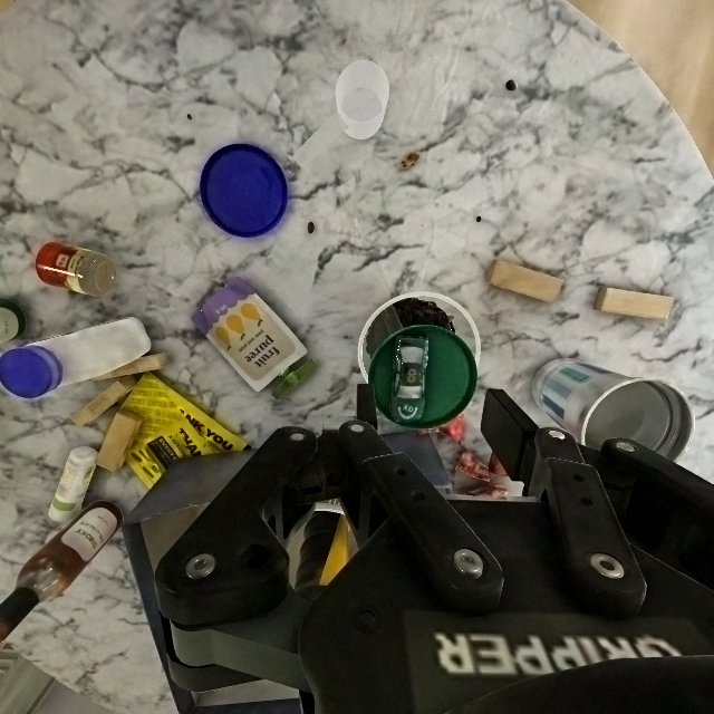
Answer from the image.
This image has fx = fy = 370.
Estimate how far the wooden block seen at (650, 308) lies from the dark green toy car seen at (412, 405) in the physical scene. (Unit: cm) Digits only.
30.7
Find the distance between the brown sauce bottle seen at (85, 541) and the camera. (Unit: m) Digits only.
0.413
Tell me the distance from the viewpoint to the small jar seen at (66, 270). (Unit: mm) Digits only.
357
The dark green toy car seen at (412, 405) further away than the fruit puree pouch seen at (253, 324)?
no
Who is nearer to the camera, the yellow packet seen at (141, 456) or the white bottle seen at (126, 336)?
white bottle
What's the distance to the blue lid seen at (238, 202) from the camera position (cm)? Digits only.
38.1
